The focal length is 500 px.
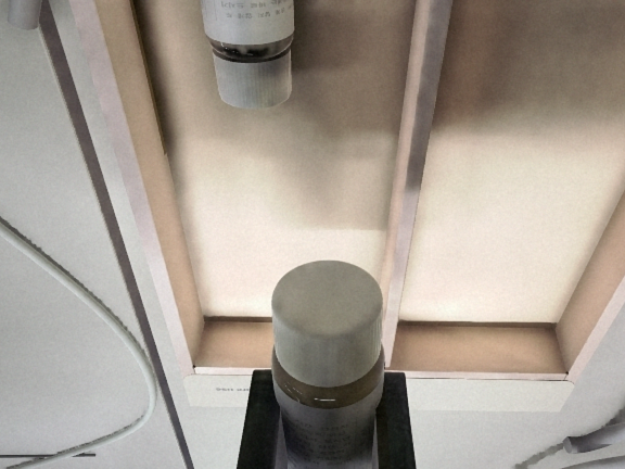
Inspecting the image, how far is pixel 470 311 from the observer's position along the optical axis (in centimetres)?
22.7

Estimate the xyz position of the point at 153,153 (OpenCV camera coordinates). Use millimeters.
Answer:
(-52, -26, 164)

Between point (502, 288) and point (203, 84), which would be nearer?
point (203, 84)

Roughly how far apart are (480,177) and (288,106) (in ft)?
0.24

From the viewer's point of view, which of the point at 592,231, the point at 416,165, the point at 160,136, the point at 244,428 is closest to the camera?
the point at 244,428

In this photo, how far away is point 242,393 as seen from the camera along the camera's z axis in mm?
231

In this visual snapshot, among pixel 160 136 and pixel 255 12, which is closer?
pixel 255 12

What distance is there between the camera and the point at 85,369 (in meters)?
0.27

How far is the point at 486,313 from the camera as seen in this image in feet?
0.74

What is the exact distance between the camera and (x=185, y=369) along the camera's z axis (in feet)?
0.72

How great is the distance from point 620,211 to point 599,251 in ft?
0.07

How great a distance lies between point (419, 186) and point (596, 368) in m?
0.18

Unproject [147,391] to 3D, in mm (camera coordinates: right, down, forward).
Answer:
(-93, 88, 285)

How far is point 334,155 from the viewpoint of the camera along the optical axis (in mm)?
175

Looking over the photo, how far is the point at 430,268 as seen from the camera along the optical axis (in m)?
0.21

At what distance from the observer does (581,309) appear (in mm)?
207

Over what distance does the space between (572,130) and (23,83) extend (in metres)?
0.19

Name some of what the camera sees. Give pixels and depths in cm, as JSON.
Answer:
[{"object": "small bottle", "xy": [307, 300], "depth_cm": 9.1}]
